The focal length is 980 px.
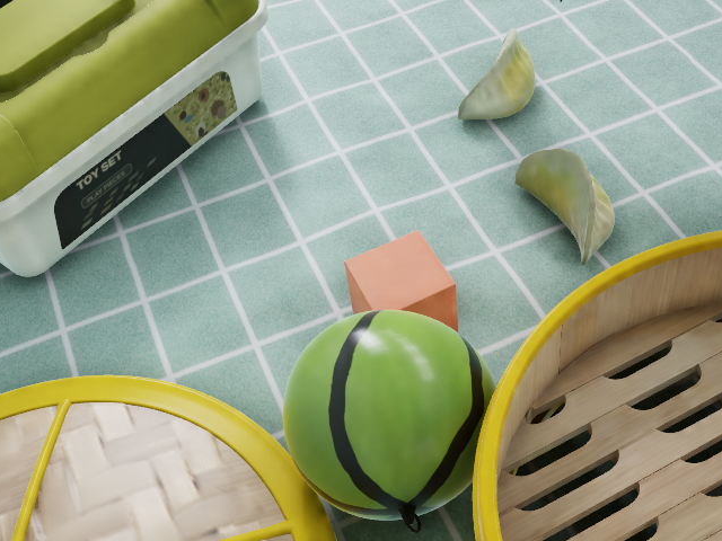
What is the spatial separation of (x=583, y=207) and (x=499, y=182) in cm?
5.5

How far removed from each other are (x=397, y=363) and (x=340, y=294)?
121 millimetres

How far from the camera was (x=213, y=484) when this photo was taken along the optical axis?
35.5 cm

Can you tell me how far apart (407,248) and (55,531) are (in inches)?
6.83

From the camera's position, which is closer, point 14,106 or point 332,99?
point 14,106

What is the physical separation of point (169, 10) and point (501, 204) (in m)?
0.18

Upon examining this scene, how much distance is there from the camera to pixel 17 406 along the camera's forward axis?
39.1cm

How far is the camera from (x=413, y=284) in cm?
39.3

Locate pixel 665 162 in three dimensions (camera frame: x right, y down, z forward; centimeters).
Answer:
(14.6, -5.2, 47.1)

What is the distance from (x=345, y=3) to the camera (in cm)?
58.4

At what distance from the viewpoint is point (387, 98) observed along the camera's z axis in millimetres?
522

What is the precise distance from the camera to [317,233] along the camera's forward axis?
0.46 meters

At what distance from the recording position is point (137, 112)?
1.456ft

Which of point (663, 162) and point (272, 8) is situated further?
point (272, 8)

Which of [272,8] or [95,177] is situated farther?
[272,8]

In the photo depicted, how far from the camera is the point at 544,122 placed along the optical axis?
498 mm

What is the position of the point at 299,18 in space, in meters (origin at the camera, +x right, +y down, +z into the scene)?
(-0.036, -0.149, 0.577)
